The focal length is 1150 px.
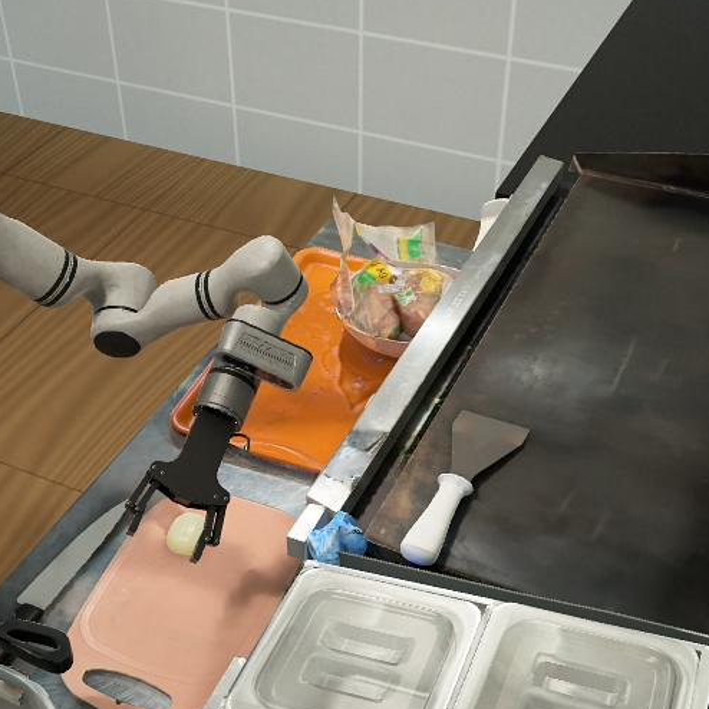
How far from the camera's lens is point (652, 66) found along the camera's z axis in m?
2.494

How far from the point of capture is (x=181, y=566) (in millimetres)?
1388

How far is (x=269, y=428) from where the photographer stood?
1589 millimetres

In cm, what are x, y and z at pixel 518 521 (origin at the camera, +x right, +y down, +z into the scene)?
(16.3, 16.7, 114.9)

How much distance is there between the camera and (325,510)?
113.4 centimetres

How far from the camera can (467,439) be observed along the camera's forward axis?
1.231 m

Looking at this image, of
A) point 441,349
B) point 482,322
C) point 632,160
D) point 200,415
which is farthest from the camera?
point 632,160

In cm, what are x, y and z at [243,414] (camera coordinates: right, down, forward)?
(-11.8, 6.3, 121.2)

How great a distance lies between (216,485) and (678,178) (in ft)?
2.748

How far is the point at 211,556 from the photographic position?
140.1 centimetres

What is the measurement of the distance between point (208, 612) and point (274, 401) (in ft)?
1.271

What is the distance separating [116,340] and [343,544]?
1.365ft

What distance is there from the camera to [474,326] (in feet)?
4.671

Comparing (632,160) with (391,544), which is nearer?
(391,544)

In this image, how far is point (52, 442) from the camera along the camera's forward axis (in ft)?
9.203

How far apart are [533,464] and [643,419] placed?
0.146 meters

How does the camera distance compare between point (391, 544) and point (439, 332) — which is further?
point (439, 332)
